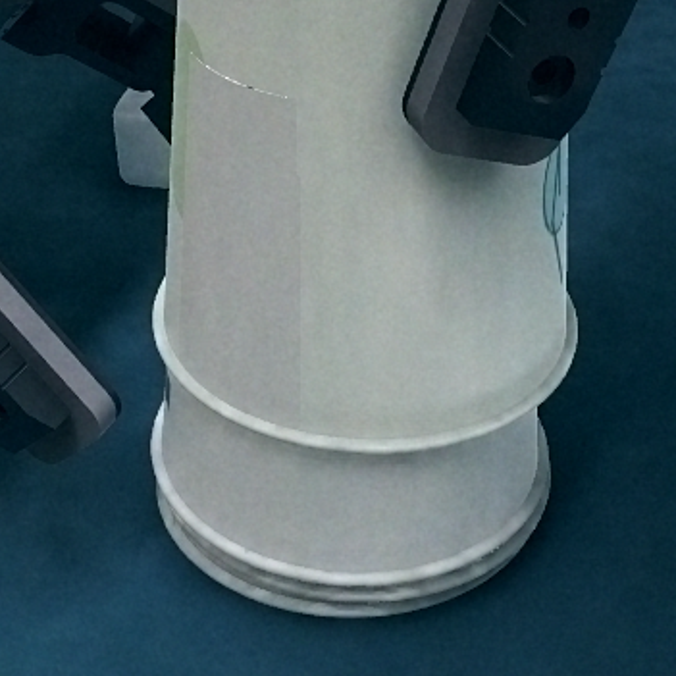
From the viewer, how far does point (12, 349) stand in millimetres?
227

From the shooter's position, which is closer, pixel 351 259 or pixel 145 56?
pixel 351 259

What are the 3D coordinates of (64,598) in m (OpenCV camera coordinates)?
(-0.049, 0.046, 0.245)

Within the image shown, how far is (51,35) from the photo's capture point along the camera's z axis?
280mm

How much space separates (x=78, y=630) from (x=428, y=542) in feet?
0.206

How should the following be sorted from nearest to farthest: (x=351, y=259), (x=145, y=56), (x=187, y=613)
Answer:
(x=351, y=259) < (x=187, y=613) < (x=145, y=56)

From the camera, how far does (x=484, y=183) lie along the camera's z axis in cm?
20.1

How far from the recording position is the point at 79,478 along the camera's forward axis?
0.885ft

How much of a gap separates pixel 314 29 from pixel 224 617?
10.7 cm

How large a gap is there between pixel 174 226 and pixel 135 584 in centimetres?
6.7

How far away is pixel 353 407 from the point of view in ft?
0.711

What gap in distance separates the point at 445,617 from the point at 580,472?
0.152 feet

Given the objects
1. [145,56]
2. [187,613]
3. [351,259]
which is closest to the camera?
[351,259]

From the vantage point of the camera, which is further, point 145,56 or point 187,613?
point 145,56

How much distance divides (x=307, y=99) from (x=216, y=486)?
75mm

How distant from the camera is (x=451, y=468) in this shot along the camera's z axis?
229mm

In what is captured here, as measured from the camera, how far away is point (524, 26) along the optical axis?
6.81 inches

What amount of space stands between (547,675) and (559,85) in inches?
4.03

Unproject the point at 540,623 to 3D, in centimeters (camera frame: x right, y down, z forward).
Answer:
(3.5, 4.9, 24.3)

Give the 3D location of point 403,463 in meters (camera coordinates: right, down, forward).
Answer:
(0.010, 0.020, 0.224)

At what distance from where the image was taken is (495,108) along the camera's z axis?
0.179 meters

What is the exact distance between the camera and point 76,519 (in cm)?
26.1
